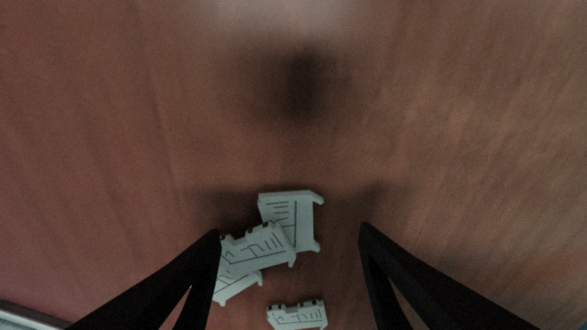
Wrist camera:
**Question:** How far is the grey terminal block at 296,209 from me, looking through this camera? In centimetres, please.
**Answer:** Approximately 13.2 cm.

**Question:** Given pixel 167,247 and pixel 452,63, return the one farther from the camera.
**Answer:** Pixel 167,247.

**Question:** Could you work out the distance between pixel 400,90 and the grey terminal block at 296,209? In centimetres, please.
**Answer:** Approximately 8.0 cm.

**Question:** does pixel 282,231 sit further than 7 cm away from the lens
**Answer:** Yes.

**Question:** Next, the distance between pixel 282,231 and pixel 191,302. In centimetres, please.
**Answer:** Approximately 5.6 cm.

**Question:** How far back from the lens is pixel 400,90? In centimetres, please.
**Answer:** Approximately 10.8 cm.

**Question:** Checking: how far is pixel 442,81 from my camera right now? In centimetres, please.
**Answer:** Approximately 10.6 cm.

